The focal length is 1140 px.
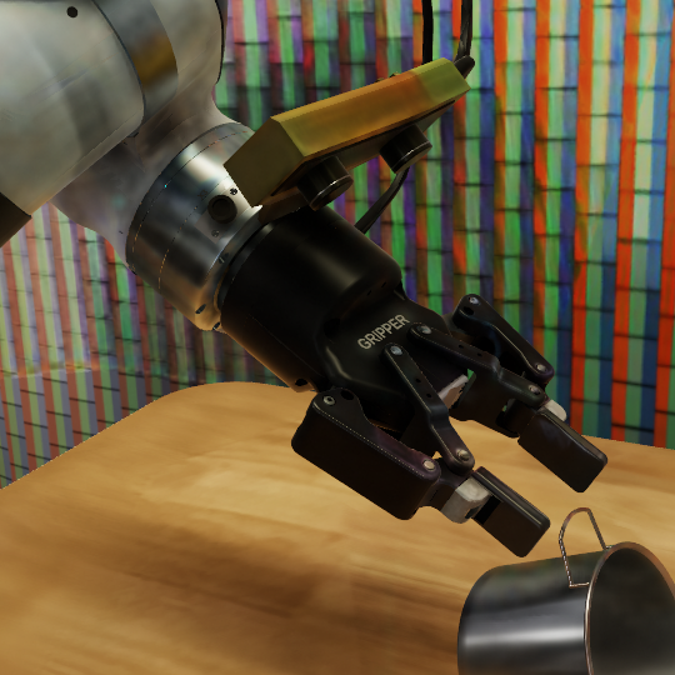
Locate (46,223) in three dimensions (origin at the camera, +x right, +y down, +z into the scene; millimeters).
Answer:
(-343, -135, 1358)

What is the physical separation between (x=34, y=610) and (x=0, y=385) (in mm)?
847

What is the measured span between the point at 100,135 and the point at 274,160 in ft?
0.245

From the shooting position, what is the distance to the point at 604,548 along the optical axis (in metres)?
0.502

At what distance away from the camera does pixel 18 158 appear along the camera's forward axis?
430 millimetres

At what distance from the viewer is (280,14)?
1.134 m

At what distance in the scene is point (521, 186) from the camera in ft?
3.476

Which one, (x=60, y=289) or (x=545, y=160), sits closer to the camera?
(x=545, y=160)

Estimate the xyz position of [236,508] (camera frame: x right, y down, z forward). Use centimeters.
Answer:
(-6.9, 11.7, 78.1)

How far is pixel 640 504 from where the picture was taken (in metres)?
0.747

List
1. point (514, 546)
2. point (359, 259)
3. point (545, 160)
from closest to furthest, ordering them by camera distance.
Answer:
point (514, 546), point (359, 259), point (545, 160)

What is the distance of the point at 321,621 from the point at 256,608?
0.042m

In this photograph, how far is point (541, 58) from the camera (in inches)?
40.08

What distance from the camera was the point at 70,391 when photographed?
4.630 ft

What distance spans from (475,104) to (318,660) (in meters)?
0.610

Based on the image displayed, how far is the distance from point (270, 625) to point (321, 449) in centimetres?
21.9

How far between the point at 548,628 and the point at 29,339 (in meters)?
1.070

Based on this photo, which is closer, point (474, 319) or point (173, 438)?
point (474, 319)

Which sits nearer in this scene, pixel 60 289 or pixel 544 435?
pixel 544 435

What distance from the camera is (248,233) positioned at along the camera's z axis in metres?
0.501

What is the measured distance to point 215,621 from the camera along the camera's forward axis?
651 mm

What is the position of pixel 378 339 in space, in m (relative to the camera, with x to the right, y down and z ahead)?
(0.018, 0.001, 0.506)

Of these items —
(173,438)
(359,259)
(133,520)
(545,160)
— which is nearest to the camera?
(359,259)
